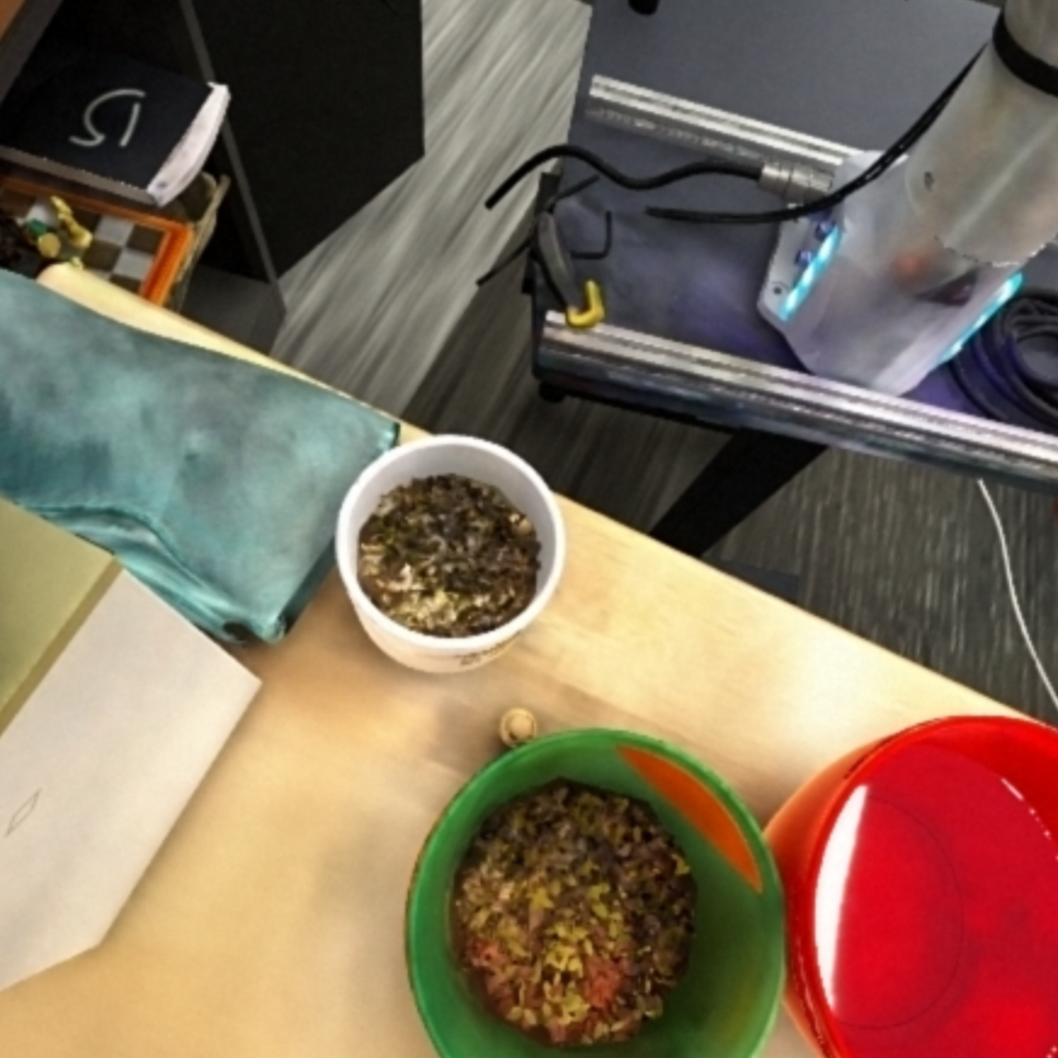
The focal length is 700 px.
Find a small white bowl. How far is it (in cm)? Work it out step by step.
Location: (464, 651)
Edges: (366, 629), (530, 465)
Size in pixels = √((530 - 366)² + (629 - 465)²) = 232 px
Real size ≈ 8.5 cm
Depth = focal length × real size / size in pixels = 700 × 8.5 / 232 = 25.6 cm
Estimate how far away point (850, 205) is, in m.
0.537
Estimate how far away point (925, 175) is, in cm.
45.8
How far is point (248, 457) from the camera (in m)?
0.273
